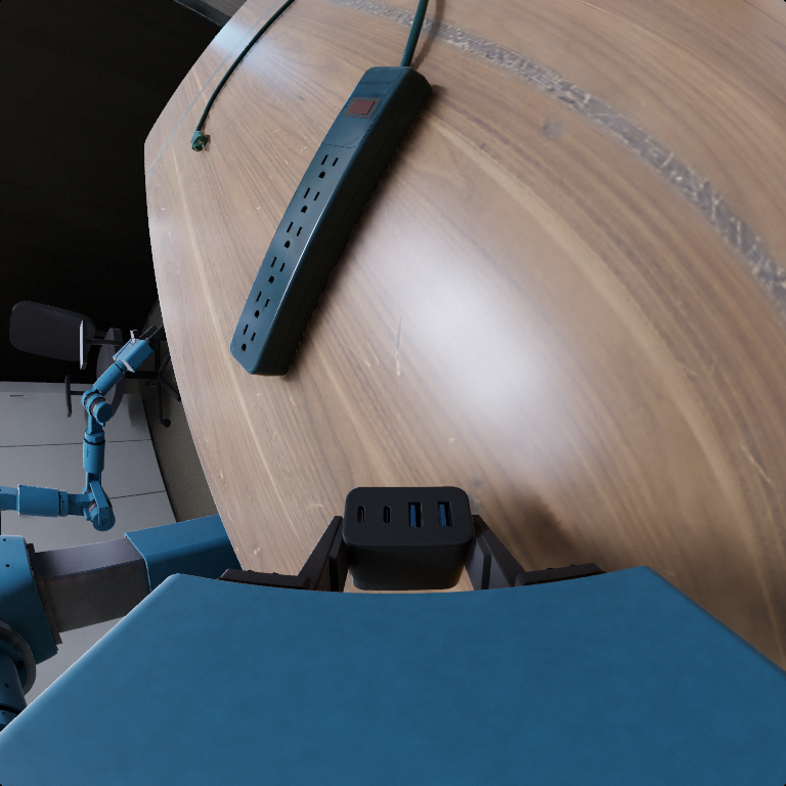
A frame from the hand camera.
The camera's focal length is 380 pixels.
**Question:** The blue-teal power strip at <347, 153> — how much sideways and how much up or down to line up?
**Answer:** left by 38 mm, then up by 231 mm

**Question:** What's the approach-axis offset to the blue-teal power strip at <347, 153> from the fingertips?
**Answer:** 68 mm

